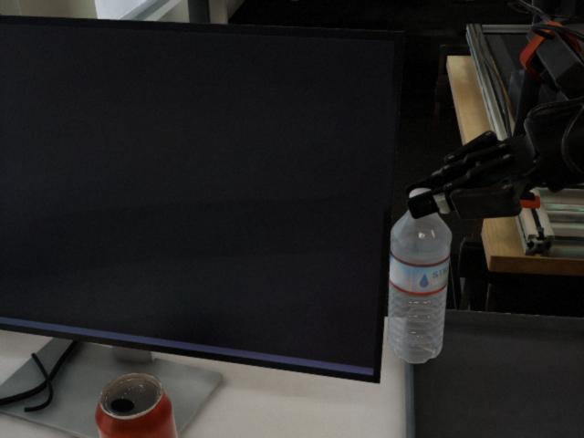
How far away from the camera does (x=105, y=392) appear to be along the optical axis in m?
0.601

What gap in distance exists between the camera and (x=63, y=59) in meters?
0.540

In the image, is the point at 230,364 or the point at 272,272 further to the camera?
the point at 230,364

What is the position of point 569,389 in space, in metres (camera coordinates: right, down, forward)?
(0.310, 0.190, 0.750)

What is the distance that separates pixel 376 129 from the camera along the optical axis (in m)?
0.510

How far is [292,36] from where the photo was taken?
1.611 ft

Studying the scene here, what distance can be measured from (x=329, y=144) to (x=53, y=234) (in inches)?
11.11

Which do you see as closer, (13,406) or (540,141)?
(540,141)

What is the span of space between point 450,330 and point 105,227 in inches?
17.99

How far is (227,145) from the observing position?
0.544m

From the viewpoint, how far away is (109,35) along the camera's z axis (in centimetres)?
52.1

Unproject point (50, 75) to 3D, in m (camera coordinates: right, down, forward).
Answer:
(-0.197, -0.118, 0.549)

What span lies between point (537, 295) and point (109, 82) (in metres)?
1.499

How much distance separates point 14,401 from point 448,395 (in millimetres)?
484

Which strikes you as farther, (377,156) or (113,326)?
(113,326)

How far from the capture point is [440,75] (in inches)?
77.79

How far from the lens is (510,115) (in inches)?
55.52
